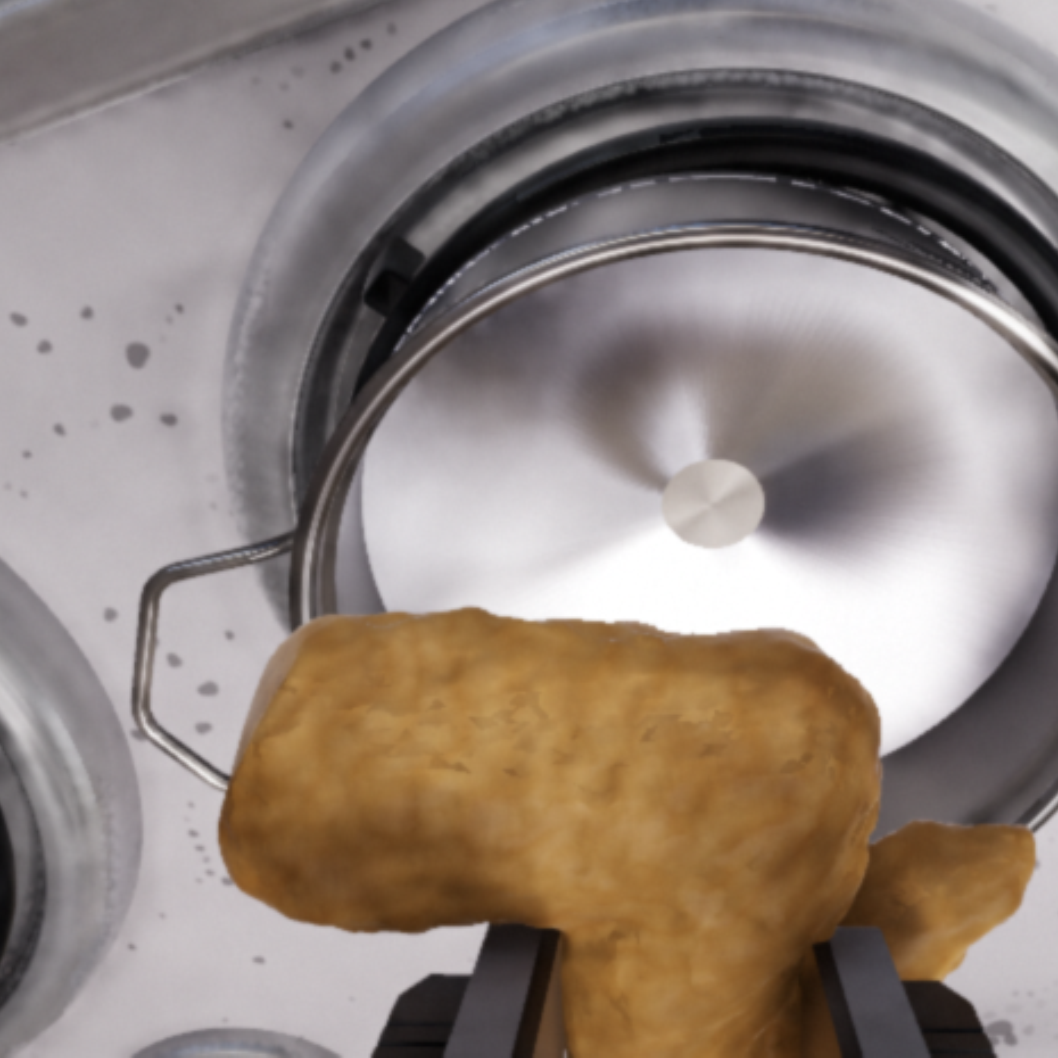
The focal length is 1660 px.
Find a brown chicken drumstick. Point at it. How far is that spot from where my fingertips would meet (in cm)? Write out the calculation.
Where the fingertips would meet: at (683, 1057), depth ≈ 14.8 cm
Brown chicken drumstick: at (535, 811), depth ≈ 13.3 cm
Ahead = object depth − fingertip depth = 13.3 − 14.8 = -1.5 cm
Right of the fingertips ≈ -1.2 cm
Down from the fingertips ≈ -2.5 cm
Straight-line distance = √(ahead² + right² + down²) = √((-1.5)² + (-1.2)² + (-2.5)²) = 3.2 cm
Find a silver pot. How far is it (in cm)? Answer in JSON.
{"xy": [849, 362], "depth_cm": 19.9}
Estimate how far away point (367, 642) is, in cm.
13.6
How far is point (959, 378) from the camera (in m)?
0.199
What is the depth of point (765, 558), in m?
0.214
